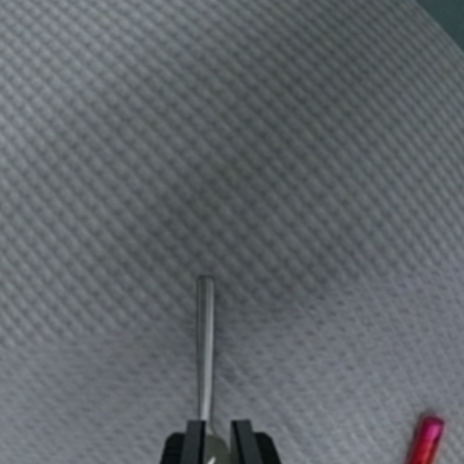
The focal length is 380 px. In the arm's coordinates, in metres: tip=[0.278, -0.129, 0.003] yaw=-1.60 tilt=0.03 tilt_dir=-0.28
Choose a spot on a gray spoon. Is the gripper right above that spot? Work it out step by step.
Gray spoon: at (205, 298)
Going straight down, the gripper lands at: (213, 378)
Gap right in the image ≈ -0.003 m
Gap up in the image ≈ 0.045 m
Image right, in the arm's axes = (cos(yaw), sin(yaw)) = (cos(-1.60), sin(-1.60)) = (-0.029, -1.000)
Image up, in the arm's axes = (-sin(yaw), cos(yaw)) = (1.000, -0.029)
Move = gap right × image right + gap up × image up = -0.003 × (-0.029, -1.000) + 0.045 × (1.000, -0.029) = (0.045, 0.002) m
New position = tip + move = (0.278, -0.129) + (0.045, 0.002) = (0.323, -0.127) m
Distance to move = √(0.045² + 0.002²) = 0.045 m
Lined up (within 0.02 m)? 0.045 ≥ 0.02, so no
